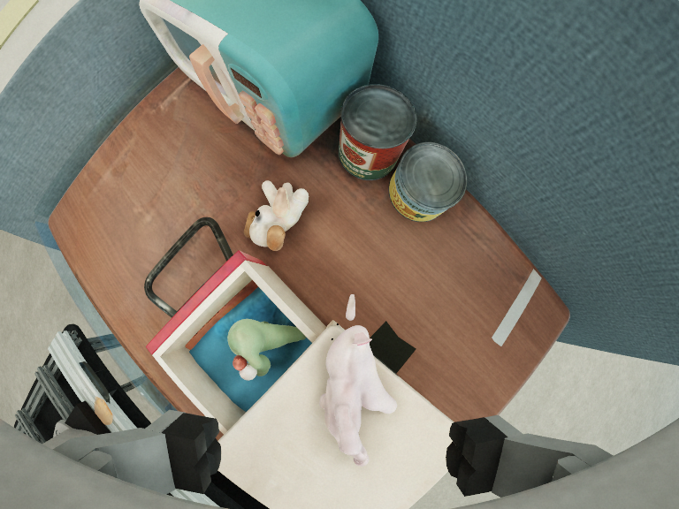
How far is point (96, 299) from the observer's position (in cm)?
29.3

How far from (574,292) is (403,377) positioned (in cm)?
21.4

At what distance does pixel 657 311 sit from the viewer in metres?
0.174

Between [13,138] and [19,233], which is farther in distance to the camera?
[19,233]

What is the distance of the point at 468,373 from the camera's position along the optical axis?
29.7cm

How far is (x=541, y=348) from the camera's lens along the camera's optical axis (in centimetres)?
30.2

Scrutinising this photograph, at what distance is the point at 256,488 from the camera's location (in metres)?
0.185

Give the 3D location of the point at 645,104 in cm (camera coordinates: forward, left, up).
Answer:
(9.4, -16.0, 7.9)

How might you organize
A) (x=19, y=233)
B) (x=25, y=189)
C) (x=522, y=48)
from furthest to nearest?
1. (x=19, y=233)
2. (x=25, y=189)
3. (x=522, y=48)

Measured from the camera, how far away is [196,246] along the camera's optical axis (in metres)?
0.303

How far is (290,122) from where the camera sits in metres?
0.218

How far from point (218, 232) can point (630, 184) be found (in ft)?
1.052

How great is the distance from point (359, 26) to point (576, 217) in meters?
0.228

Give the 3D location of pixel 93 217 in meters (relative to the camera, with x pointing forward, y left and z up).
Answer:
(0.302, 0.303, 0.045)

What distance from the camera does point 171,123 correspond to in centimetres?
31.6

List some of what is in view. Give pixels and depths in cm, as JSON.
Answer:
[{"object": "pineapple can", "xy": [419, 176], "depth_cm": 26.4}, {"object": "pink plush toy", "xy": [343, 415], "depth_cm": 16.8}, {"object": "green plush toy", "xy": [260, 337], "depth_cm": 21.4}, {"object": "open drawer", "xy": [197, 380], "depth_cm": 23.0}]

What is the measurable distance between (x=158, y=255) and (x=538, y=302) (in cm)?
42.6

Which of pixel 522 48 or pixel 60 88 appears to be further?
pixel 60 88
